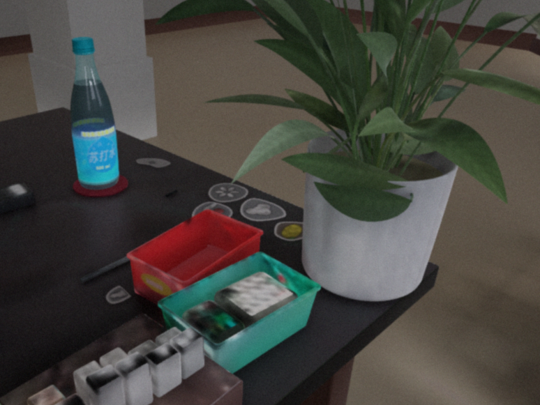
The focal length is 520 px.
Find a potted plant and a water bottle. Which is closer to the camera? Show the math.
Potted plant: pixel (381, 197), depth ≈ 49.0 cm
Water bottle: pixel (88, 136), depth ≈ 79.4 cm
Depths: 49.0 < 79.4
Closer: potted plant
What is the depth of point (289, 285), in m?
0.572
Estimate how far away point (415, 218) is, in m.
0.539
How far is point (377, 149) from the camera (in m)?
0.571
